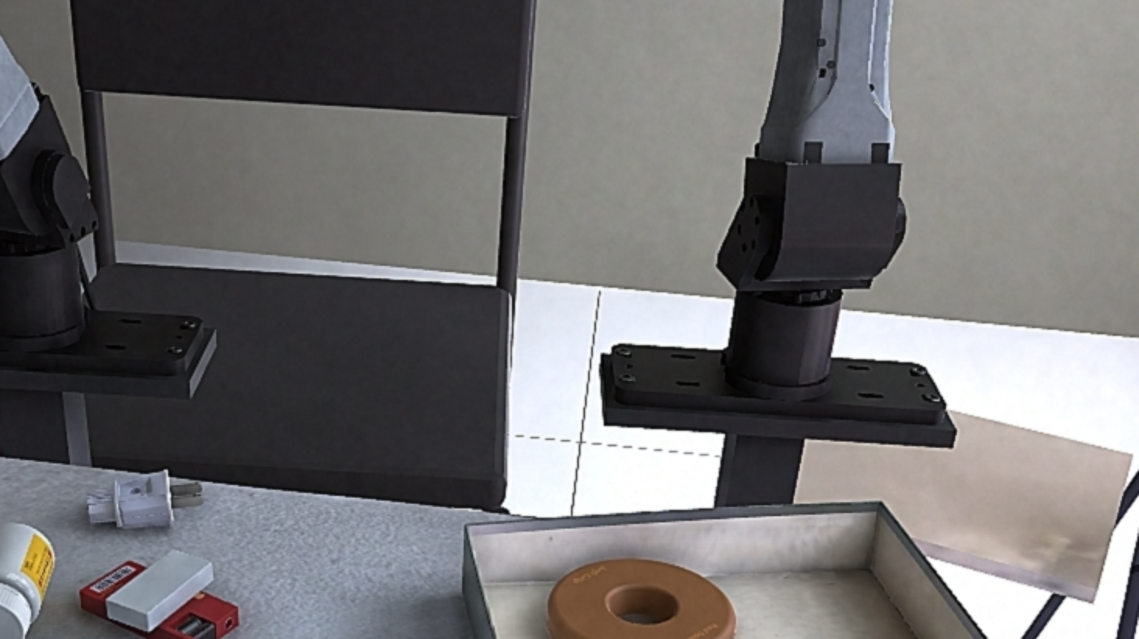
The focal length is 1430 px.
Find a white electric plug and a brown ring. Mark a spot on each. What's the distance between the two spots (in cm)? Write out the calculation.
White electric plug: pixel (143, 510), depth ≈ 73.2 cm
Brown ring: pixel (704, 614), depth ≈ 65.8 cm
Gap in the image plane ≈ 28.0 cm
Depth gap = 73.2 − 65.8 = 7.4 cm
Straight-line distance = √(gap in the image plane² + depth gap²) = √(28.0² + 7.4²) = 29.0 cm
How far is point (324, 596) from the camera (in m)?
0.697
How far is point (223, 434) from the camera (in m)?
1.087
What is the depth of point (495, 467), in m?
1.066
